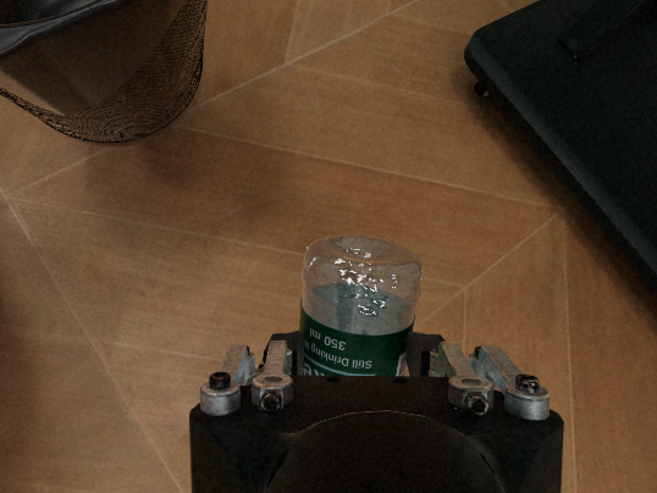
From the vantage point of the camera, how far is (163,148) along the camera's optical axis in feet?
1.875

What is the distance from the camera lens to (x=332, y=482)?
6.9cm

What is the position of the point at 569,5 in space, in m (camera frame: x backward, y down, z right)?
(-0.668, -0.350, 0.349)

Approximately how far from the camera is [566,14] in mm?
660

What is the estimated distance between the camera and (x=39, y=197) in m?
0.522

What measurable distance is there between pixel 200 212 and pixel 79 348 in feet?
0.656

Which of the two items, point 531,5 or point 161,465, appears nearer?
point 161,465

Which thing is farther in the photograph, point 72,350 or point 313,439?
point 72,350

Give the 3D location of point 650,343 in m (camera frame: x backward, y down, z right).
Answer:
(-0.611, 0.127, 0.422)

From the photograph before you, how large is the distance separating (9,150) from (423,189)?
20.50 inches

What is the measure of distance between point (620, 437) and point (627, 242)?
0.236 metres

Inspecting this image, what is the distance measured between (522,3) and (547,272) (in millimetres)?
479

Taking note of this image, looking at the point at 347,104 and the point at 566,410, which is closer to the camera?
the point at 566,410

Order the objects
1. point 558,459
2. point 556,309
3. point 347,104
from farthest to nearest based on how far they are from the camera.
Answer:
point 347,104 → point 556,309 → point 558,459

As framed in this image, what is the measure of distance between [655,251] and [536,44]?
0.311 meters

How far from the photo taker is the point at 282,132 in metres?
0.611

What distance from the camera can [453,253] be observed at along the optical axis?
0.600 meters

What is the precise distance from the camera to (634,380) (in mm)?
589

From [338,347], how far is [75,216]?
0.449 m

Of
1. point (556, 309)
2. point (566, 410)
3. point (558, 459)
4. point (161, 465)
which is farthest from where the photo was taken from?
point (556, 309)

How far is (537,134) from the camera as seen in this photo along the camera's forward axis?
589 millimetres

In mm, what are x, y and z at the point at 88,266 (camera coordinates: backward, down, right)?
(-508, 23, -272)

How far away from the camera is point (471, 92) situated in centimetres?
69.6
